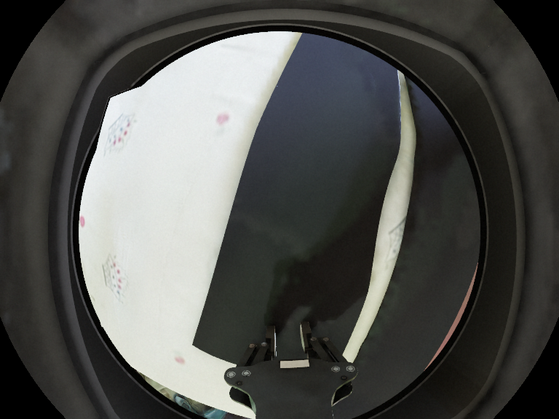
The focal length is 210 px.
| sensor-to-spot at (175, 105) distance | 18 cm |
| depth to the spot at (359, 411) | 17 cm |
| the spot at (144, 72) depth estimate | 1 cm |
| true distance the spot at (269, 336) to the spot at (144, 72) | 19 cm |
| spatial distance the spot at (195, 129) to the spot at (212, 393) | 32 cm |
